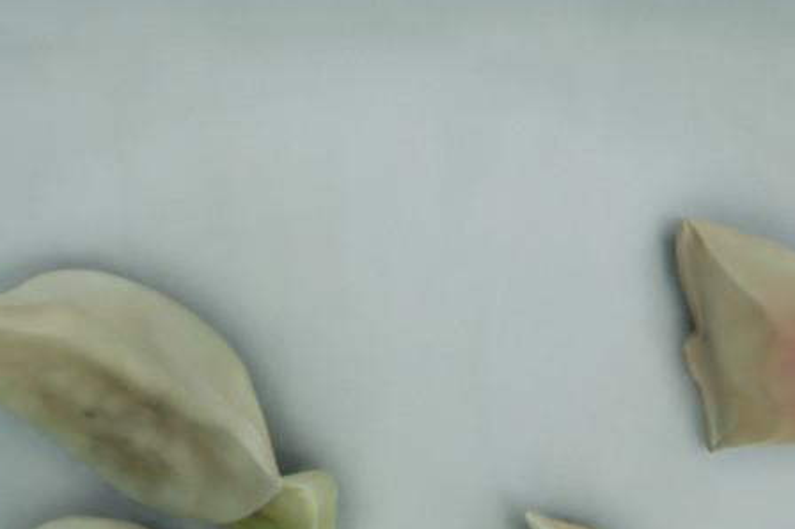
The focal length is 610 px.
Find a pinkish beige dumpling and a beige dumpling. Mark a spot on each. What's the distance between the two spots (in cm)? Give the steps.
Pinkish beige dumpling: at (747, 366), depth ≈ 10.5 cm
Beige dumpling: at (32, 339), depth ≈ 9.1 cm
Offset across the image ≈ 11.7 cm
Depth offset = 10.5 - 9.1 = 1.4 cm
Total distance = sqrt(offset across the image^2 + depth offset^2) = sqrt(11.7^2 + 1.4^2) = 11.8 cm
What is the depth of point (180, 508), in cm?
11.1
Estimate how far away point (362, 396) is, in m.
0.122
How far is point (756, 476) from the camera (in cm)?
12.7
